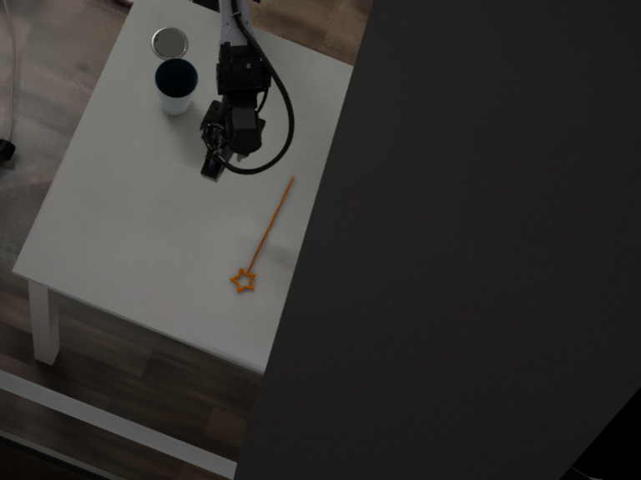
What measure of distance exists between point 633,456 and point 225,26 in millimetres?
1209

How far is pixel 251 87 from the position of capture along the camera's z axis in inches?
165.46

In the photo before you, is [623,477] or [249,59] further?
[623,477]

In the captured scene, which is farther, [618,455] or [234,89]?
[618,455]

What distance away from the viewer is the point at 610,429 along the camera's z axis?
4.751 m

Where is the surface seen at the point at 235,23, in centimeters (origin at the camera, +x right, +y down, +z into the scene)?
(-14.2, -36.3, 419.9)

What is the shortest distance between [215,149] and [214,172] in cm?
5.0

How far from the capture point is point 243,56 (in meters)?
4.188

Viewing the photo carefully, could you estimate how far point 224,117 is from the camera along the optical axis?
4292mm

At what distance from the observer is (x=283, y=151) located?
420.0 centimetres

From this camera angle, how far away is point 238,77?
4.184m

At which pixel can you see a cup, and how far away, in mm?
(181, 77), 4573 mm

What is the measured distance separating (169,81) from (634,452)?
3.699ft

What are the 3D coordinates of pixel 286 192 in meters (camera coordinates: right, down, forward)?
(-0.062, -0.088, 4.576)

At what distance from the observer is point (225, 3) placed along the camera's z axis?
13.801 feet

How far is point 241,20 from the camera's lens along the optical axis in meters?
4.201

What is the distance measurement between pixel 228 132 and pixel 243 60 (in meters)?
0.127

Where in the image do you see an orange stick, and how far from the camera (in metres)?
(251,286), 4.516 metres
